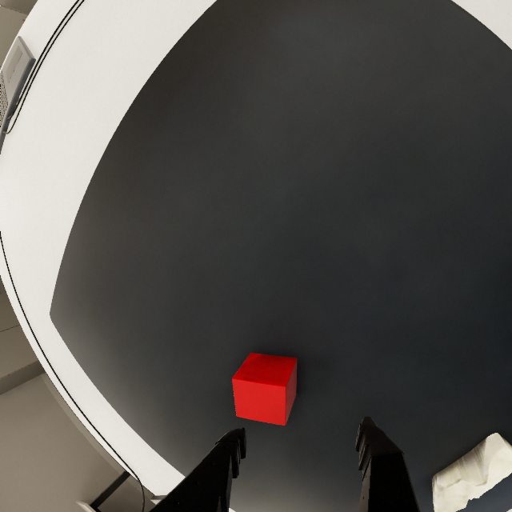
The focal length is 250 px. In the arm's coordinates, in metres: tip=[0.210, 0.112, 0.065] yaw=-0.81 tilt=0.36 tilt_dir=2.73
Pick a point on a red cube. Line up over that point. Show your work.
Red cube: at (274, 386)
Spot straight below the gripper: (303, 361)
Offset right in the picture ~ -0.011 m
Offset up in the picture ~ 0.000 m
Picture right, in the arm's axes = (cos(yaw), sin(yaw)) = (cos(-0.81), sin(-0.81)) = (0.689, -0.724)
Picture up, in the arm's axes = (-sin(yaw), cos(yaw)) = (0.724, 0.689)
Move = offset right * picture right + offset up * picture up = -0.011 * (0.689, -0.724) + 0.000 * (0.724, 0.689) = (-0.008, 0.008) m
New position = tip + move = (0.210, 0.112) + (-0.008, 0.008) = (0.202, 0.120) m
Length of the move = sqrt((-0.008)**2 + 0.008**2) = 0.011 m
Already lined up (within 0.02 m)? 0.011 < 0.02, so yes
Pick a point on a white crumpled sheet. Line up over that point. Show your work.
White crumpled sheet: at (438, 477)
Spot straight below the gripper: (303, 361)
Offset right in the picture ~ 0.130 m
Offset up in the picture ~ -0.113 m
Picture right, in the arm's axes = (cos(yaw), sin(yaw)) = (cos(-0.81), sin(-0.81)) = (0.689, -0.724)
Picture up, in the arm's axes = (-sin(yaw), cos(yaw)) = (0.724, 0.689)
Move = offset right * picture right + offset up * picture up = 0.130 * (0.689, -0.724) + (-0.113) * (0.724, 0.689) = (0.008, -0.172) m
New position = tip + move = (0.210, 0.112) + (0.008, -0.172) = (0.218, -0.060) m
Length of the move = sqrt(0.008**2 + (-0.172)**2) = 0.172 m
Already lined up (within 0.02 m)? 0.172 >= 0.02, so no
